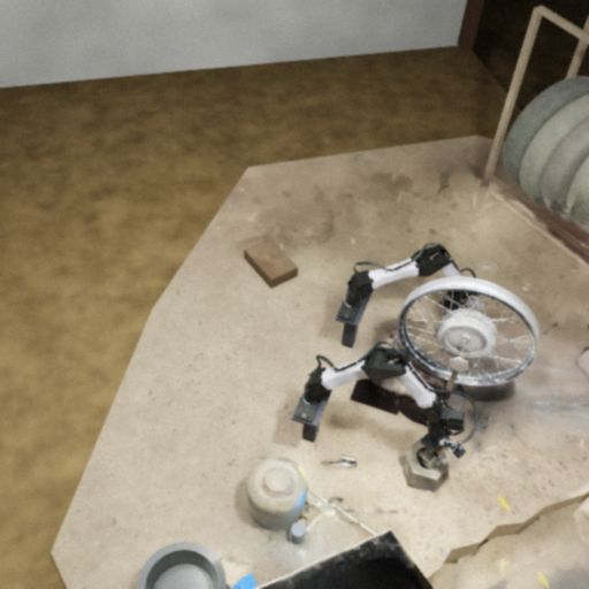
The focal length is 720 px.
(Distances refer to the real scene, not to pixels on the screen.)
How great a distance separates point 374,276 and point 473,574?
115.1cm

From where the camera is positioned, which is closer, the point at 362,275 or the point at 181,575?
the point at 181,575

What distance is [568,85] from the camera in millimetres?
3111

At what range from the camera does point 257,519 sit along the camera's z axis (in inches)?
99.13

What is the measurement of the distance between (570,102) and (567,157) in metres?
0.276

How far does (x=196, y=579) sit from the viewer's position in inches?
94.48

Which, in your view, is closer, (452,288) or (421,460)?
(452,288)

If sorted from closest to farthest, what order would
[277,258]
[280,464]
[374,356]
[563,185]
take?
[374,356] → [280,464] → [563,185] → [277,258]

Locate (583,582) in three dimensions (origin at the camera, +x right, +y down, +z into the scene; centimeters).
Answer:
(104.0, 103.6, 259.2)

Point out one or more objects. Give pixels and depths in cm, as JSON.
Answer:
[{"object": "rack", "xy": [556, 17], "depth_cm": 285.7}, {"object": "brown rectangular block", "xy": [258, 255], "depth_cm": 336.8}]

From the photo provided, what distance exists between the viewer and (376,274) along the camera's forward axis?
282.5 cm

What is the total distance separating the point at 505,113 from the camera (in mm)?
3281

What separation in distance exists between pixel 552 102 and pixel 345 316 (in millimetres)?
1306

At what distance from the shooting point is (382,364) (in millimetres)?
2296

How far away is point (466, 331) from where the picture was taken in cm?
261.2

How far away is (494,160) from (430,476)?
64.37 inches

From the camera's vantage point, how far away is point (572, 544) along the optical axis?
2672 mm

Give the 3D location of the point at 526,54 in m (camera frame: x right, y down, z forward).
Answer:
(0.984, -1.018, 3.060)
